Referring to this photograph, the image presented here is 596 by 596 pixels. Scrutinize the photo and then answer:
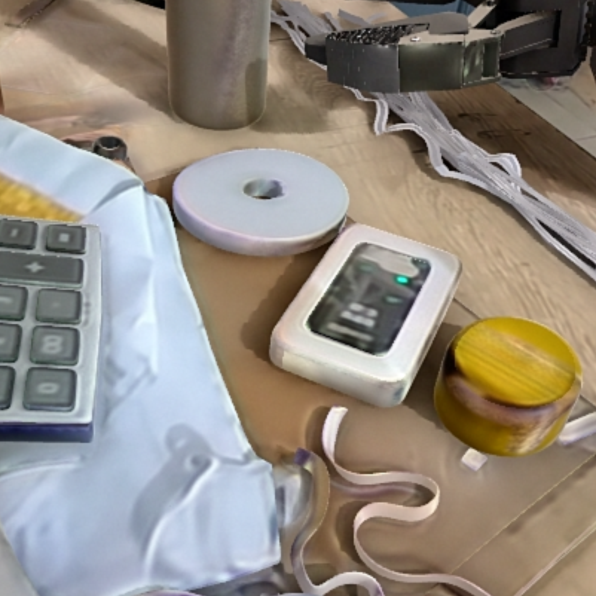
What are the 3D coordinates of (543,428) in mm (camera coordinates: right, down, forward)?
(93, 49, 293)

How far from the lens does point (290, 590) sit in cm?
25.5

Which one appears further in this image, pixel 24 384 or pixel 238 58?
pixel 238 58

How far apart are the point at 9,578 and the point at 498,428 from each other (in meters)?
0.17

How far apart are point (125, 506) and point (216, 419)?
51mm

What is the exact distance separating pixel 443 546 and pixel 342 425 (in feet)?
0.20

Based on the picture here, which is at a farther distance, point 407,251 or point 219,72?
point 219,72

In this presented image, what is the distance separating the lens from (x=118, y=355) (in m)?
0.32

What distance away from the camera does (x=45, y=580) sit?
245 millimetres

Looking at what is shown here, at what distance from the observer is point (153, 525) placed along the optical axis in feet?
0.85

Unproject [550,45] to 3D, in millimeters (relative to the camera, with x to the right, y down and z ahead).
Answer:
(135, -135, 415)

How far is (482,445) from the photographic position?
0.30m

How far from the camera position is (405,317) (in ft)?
1.10

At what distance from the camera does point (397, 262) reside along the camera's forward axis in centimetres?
36.3

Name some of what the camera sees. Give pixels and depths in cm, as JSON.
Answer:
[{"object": "white rounded rectangular box", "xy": [375, 287], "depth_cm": 34.8}, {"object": "short yellow cylinder", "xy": [510, 403], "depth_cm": 28.9}]

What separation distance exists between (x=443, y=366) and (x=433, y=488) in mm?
49

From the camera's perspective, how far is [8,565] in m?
0.24

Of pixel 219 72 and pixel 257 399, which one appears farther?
pixel 219 72
